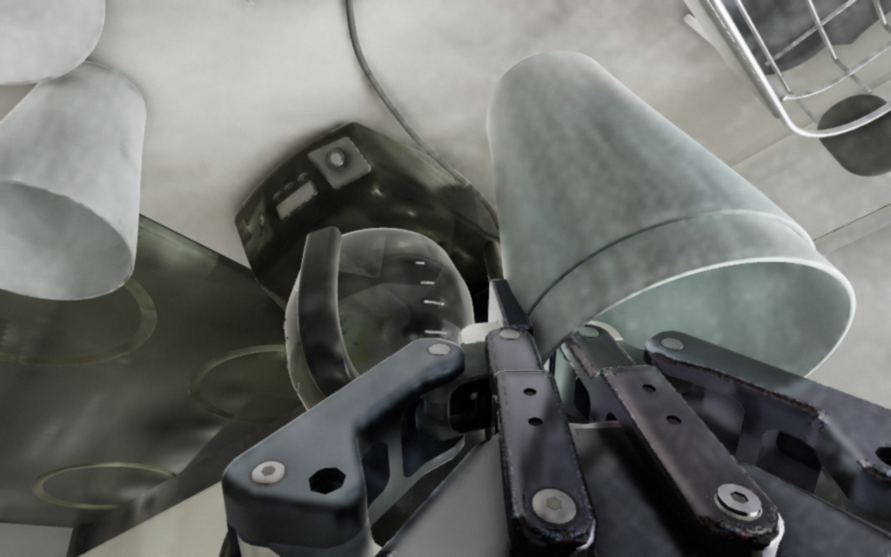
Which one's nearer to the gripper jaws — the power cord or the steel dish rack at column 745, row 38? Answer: the power cord
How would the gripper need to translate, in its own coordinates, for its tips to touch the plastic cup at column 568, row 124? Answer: right by 17 mm / up by 56 mm / forward by 19 mm
